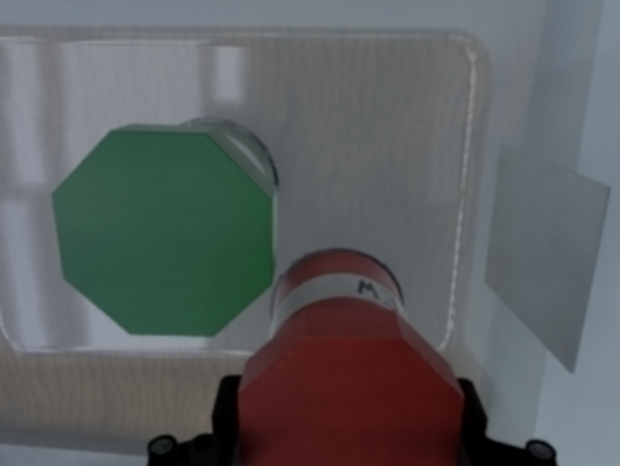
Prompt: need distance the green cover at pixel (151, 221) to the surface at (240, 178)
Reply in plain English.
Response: The green cover at pixel (151, 221) and the surface at (240, 178) sit about 2.8 cm from each other.

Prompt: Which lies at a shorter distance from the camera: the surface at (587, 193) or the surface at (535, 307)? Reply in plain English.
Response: In this photo, of the surface at (587, 193) and the surface at (535, 307), the one closer to the camera is the surface at (587, 193).

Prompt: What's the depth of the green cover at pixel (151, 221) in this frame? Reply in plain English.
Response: From the viewpoint of this photo, the green cover at pixel (151, 221) is 14.4 cm away.

